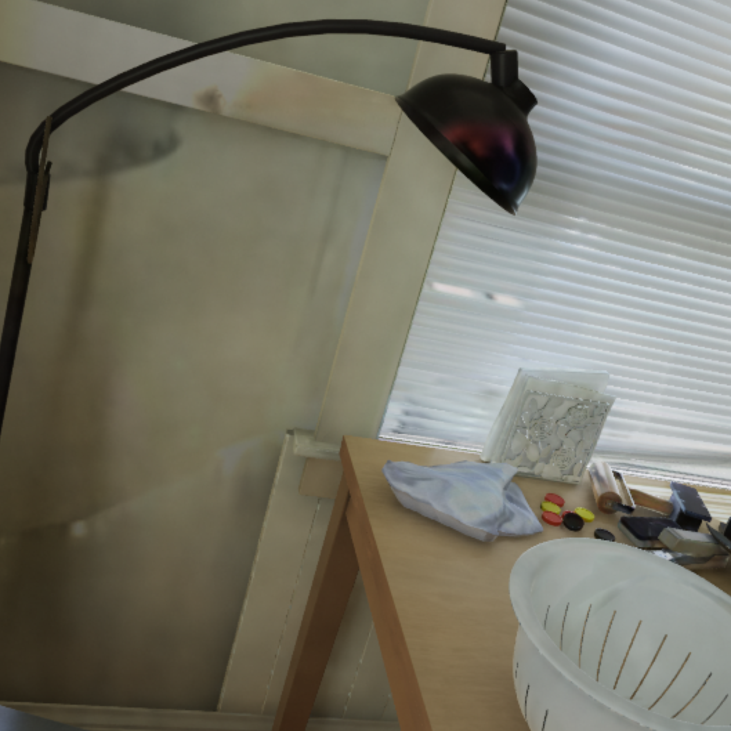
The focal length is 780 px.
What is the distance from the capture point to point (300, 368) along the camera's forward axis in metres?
1.303

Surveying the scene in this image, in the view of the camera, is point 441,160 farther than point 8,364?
Yes

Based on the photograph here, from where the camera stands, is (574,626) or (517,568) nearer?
(517,568)

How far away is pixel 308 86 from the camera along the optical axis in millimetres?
1088

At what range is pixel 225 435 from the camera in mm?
1330

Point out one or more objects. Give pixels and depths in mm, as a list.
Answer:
- pale blue cloth [447,487]: 1122 mm
- lamp [481,120]: 841 mm
- white carved napkin holder [518,444]: 1293 mm

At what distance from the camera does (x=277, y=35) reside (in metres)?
0.868

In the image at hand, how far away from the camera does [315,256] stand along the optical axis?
4.024 ft

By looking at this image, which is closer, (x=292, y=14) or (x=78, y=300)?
(x=292, y=14)

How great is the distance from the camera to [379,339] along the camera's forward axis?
4.148 ft

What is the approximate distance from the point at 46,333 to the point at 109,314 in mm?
99

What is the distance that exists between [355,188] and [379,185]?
37 mm

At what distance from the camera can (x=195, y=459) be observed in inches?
52.66

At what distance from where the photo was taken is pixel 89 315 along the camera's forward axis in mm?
1198

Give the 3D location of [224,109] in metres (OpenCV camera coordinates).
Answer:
(-0.198, -0.360, 1.083)

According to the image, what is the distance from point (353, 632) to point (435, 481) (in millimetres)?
551

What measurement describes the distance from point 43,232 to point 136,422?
0.338 m

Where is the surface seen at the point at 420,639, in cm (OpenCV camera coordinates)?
(6.2, 30.6, 88.3)
